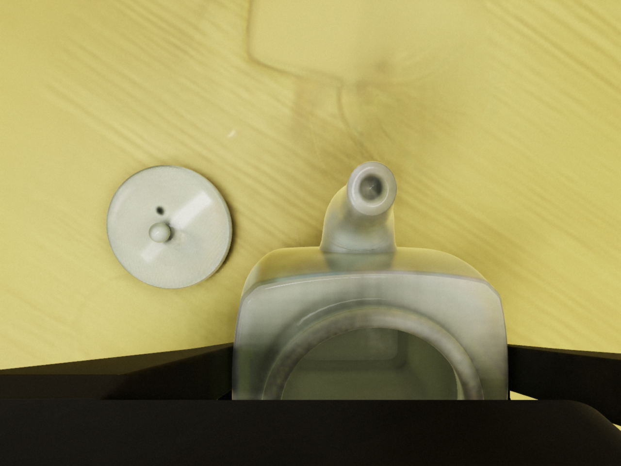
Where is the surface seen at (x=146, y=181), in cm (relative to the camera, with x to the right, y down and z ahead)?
(-7.0, -2.2, 17.8)

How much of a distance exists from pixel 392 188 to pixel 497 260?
0.436 feet

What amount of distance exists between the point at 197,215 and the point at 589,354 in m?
0.146

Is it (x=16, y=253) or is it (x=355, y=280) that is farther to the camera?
(x=16, y=253)

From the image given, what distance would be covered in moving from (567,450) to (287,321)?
0.203 feet

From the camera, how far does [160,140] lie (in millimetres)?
190

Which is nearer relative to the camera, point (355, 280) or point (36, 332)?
point (355, 280)

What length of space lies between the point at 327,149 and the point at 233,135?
4.3 cm

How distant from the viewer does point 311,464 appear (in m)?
0.036

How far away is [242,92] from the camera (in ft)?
0.611

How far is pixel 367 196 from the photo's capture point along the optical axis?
0.296 feet

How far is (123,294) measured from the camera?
0.201m

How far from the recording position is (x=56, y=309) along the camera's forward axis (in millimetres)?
203

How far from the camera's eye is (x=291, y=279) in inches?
3.53

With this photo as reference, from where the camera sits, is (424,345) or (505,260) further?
(505,260)

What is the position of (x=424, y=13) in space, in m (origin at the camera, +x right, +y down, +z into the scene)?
(0.049, -0.094, 0.180)

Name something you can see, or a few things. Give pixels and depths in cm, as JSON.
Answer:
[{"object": "gray teapot lid", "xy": [187, 222], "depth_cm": 17.8}]

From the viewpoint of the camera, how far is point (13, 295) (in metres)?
0.202
